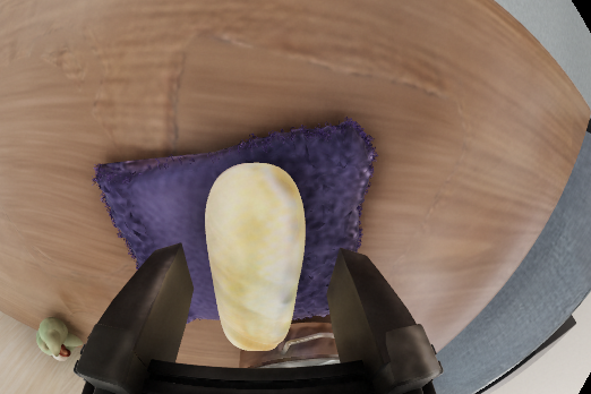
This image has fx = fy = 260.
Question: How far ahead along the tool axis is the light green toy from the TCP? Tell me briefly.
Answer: 19 mm ahead.

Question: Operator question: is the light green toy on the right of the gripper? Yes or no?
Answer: No

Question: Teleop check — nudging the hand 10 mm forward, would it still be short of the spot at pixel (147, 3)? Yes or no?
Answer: Yes

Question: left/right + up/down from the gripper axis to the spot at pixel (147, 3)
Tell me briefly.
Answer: Move 38 mm to the left and 92 mm up.

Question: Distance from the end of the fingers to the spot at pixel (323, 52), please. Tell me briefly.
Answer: 79 mm, roughly.

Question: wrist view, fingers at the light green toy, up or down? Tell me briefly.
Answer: Go down to aim at the light green toy.

